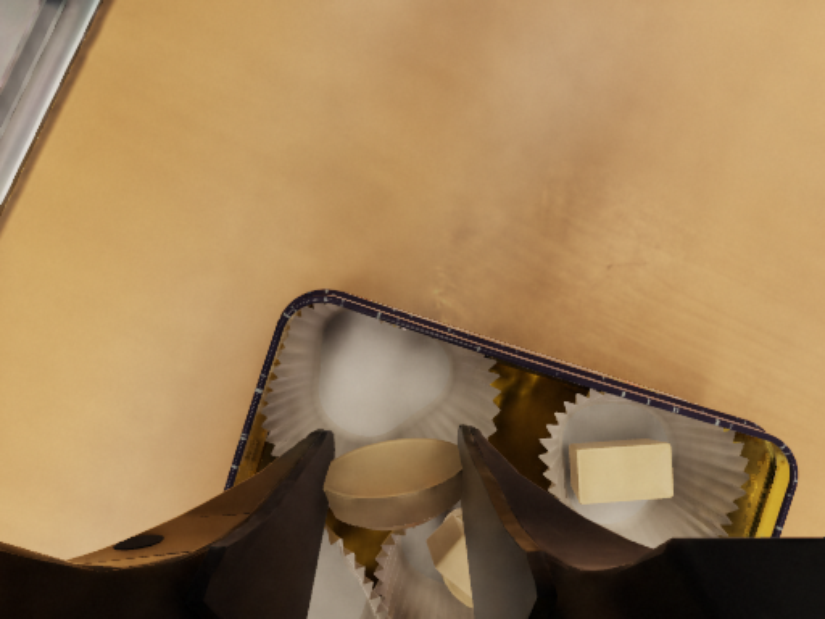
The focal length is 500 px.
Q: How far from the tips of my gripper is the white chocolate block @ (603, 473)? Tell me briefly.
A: Distance is 3.9 inches.
